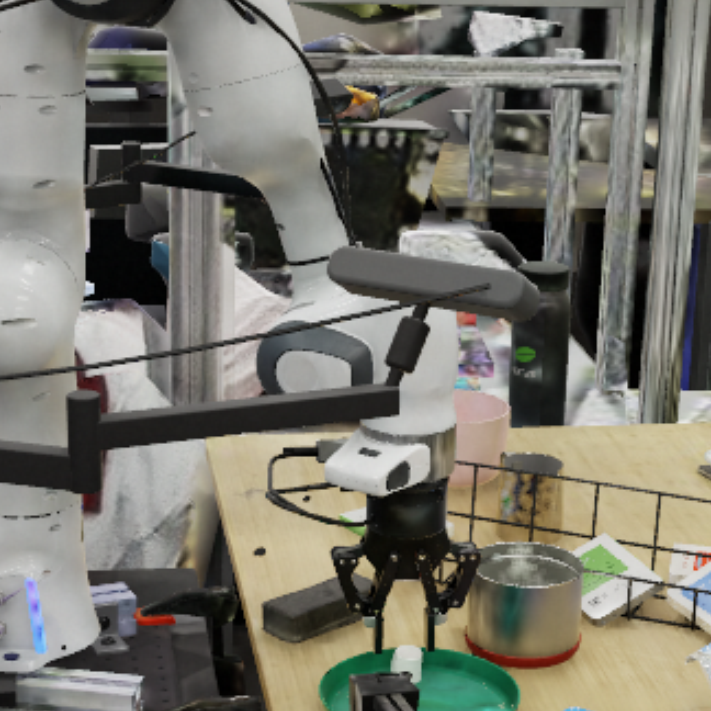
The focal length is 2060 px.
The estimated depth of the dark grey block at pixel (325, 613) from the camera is 204 centimeters.
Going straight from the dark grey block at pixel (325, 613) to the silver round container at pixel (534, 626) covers 21 centimeters.
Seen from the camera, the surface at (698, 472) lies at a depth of 249 centimeters.
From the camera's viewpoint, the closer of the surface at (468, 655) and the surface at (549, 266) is the surface at (468, 655).
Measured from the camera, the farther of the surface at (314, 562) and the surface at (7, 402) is the surface at (314, 562).
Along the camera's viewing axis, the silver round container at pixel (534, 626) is 196 centimeters out.
